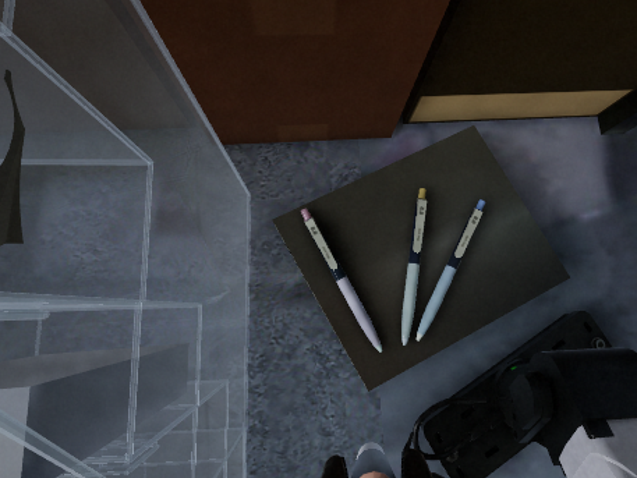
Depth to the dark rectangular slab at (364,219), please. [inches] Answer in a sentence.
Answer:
From where the picture was taken, the dark rectangular slab at (364,219) is about 17.3 inches away.
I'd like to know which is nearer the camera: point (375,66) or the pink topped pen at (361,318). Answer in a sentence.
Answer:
Between point (375,66) and the pink topped pen at (361,318), the one closer to the camera is point (375,66).
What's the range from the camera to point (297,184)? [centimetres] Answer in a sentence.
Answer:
Point (297,184) has a depth from the camera of 48.5 centimetres.
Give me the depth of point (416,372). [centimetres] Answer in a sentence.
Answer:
Looking through the camera, point (416,372) is about 45.8 centimetres away.
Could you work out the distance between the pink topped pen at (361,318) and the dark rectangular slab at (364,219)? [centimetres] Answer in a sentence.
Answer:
A straight line from the pink topped pen at (361,318) to the dark rectangular slab at (364,219) would be 9.2 centimetres long.
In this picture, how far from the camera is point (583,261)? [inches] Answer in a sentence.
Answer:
In camera coordinates, point (583,261) has a depth of 18.6 inches.
